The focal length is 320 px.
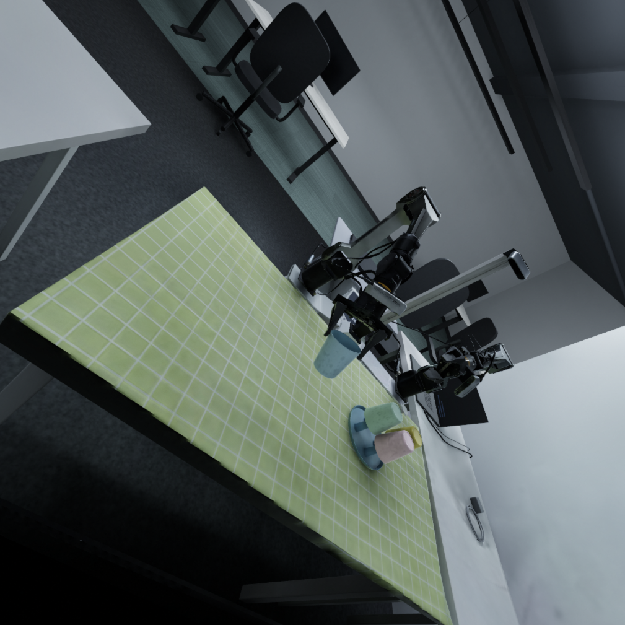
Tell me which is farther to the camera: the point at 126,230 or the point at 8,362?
the point at 126,230

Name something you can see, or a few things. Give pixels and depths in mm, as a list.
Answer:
- pink cup (394, 446): 827 mm
- green cup (386, 414): 851 mm
- light blue cup (339, 351): 633 mm

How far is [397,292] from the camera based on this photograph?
97.37 inches

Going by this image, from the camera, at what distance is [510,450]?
6.320 feet

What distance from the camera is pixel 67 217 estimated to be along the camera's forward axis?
4.396 feet

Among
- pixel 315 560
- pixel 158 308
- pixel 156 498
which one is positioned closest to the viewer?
pixel 158 308

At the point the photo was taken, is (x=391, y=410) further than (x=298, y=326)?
No

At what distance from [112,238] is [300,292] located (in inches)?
39.97

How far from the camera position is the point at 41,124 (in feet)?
1.840

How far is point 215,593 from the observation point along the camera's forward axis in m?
1.133

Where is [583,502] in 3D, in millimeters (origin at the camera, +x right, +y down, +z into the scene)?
(1342, 941, 1584)

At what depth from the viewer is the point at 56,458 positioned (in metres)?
0.960

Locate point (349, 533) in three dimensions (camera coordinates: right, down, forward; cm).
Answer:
(8.2, 48.6, 70.7)

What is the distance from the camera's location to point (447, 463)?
4.596 ft

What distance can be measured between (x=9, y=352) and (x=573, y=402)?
2.640 meters

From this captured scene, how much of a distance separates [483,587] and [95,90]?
1848mm

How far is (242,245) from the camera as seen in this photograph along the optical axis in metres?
0.894

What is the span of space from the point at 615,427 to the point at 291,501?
196.6 cm
